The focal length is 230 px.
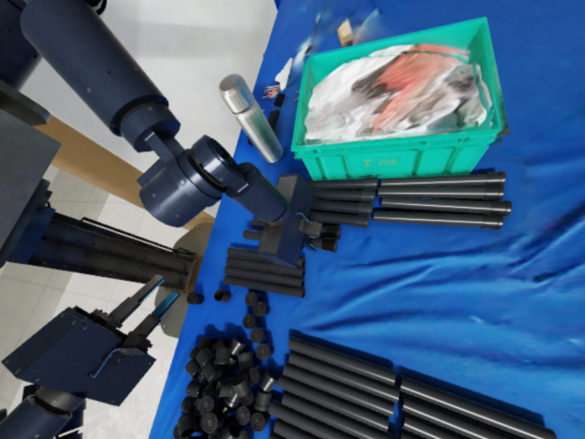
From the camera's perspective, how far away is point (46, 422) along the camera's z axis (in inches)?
10.60

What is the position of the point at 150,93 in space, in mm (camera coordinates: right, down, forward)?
(-151, -134, 268)

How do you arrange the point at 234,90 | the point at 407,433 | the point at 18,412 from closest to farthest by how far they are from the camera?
the point at 18,412 < the point at 407,433 < the point at 234,90

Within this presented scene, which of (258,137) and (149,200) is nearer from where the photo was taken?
(149,200)

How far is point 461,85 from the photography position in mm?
486

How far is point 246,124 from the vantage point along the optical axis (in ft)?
1.968

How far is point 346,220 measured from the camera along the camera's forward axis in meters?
0.549

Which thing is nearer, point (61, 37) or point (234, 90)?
point (61, 37)

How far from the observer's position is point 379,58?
58.6 cm

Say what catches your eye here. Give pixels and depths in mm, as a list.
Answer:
- capped tube (469, 192): 481 mm
- steel vacuum flask (261, 131): 629 mm

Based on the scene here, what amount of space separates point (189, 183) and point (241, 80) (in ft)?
1.221

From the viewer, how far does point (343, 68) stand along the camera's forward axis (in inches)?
23.32

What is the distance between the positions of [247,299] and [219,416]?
0.769 ft

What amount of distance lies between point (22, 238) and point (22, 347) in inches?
16.31

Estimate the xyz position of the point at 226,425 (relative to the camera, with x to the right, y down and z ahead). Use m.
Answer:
(-0.137, 0.431, 0.456)

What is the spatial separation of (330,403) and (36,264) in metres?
0.759

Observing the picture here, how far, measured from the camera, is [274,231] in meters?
0.397

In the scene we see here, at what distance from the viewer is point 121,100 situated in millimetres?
254
